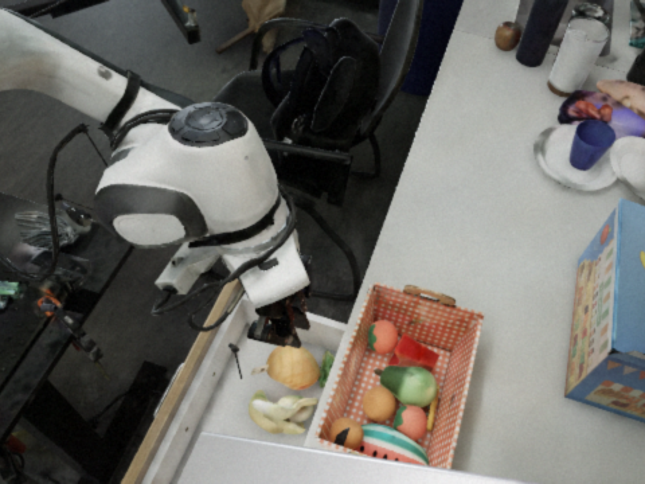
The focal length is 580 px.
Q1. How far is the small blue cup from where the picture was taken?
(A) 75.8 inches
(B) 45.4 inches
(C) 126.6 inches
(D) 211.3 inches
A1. (B) 45.4 inches

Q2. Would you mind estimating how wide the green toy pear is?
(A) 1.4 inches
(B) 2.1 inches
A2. (B) 2.1 inches

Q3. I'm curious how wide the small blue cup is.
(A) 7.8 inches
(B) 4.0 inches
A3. (B) 4.0 inches

